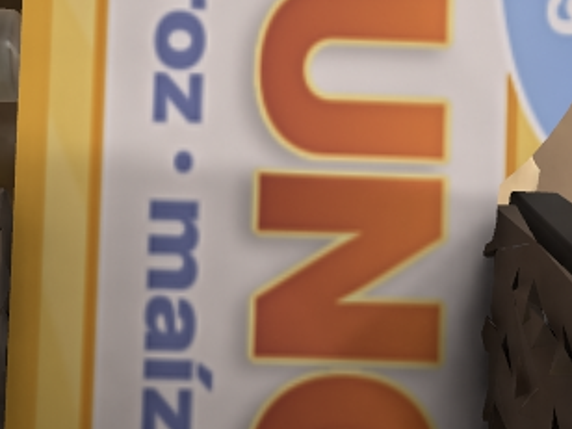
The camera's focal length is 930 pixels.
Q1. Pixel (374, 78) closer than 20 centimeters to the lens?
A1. Yes

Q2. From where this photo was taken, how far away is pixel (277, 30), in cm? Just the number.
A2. 7.7

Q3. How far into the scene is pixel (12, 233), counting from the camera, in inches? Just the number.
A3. 3.0

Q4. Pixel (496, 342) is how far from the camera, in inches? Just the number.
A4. 2.9

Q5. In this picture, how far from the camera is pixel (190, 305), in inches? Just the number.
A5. 3.0

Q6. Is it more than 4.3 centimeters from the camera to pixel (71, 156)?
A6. Yes

